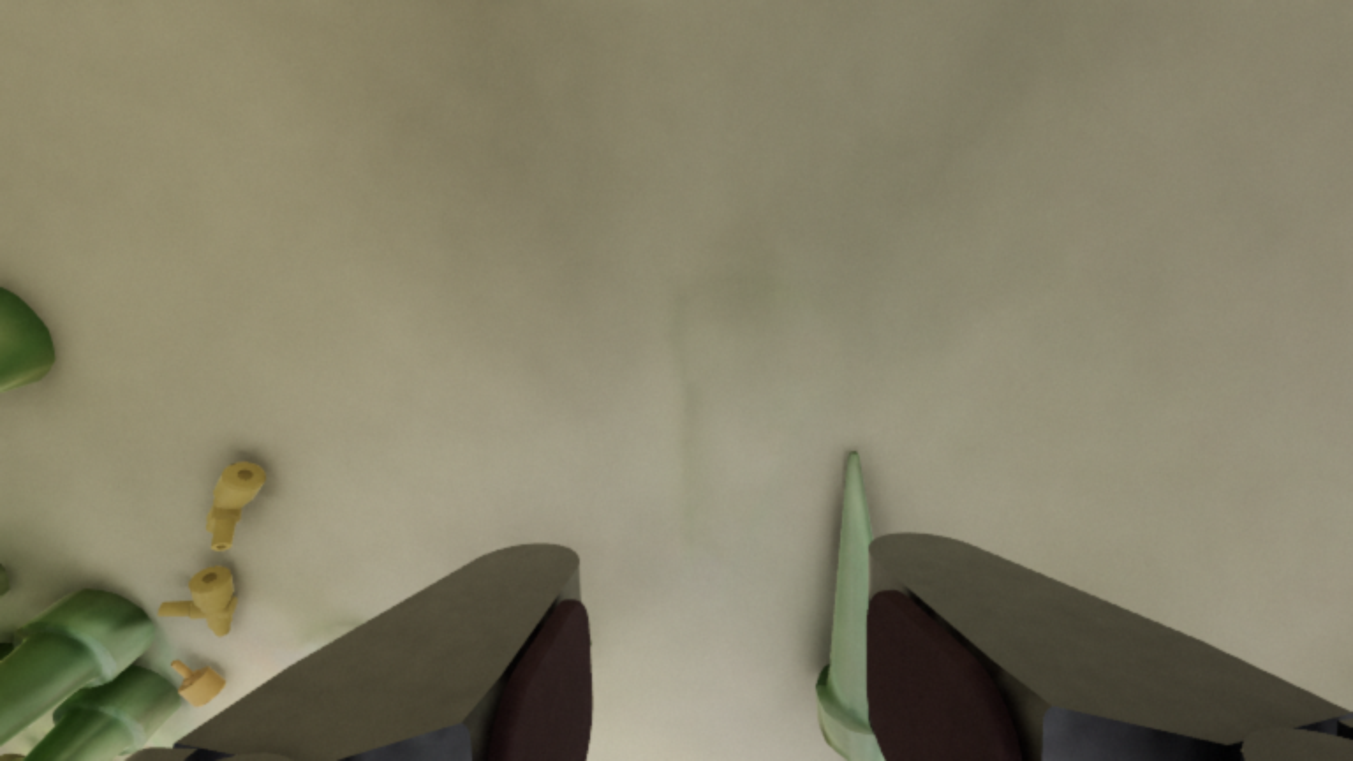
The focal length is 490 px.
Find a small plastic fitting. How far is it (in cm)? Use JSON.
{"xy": [212, 682], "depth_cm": 17.5}
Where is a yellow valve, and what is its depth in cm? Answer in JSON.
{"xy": [217, 582], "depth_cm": 15.5}
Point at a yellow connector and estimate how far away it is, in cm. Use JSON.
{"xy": [243, 483], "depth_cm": 13.9}
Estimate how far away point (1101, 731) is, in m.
0.050
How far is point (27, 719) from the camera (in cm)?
14.2
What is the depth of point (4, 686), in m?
0.140
